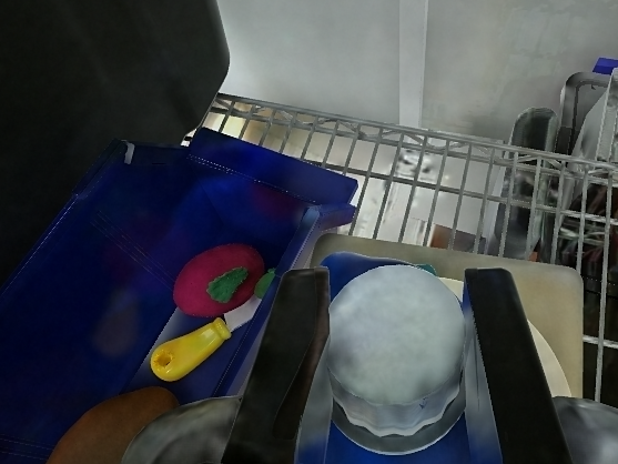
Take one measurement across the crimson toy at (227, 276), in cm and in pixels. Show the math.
Actual size ≈ 6.6 cm
Opposite edges: (173, 298), (263, 263)
Size in pixels = √((263 - 173)² + (298 - 263)²) = 97 px
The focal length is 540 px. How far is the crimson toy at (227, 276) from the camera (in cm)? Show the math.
Distance from the camera = focal length · actual size / size in pixels = 540 · 6.6 / 97 = 36.7 cm
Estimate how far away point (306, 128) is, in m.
0.516
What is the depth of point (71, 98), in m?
0.322
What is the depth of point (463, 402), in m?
0.085
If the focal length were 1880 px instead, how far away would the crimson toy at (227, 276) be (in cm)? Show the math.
Distance from the camera = focal length · actual size / size in pixels = 1880 · 6.6 / 97 = 127.9 cm
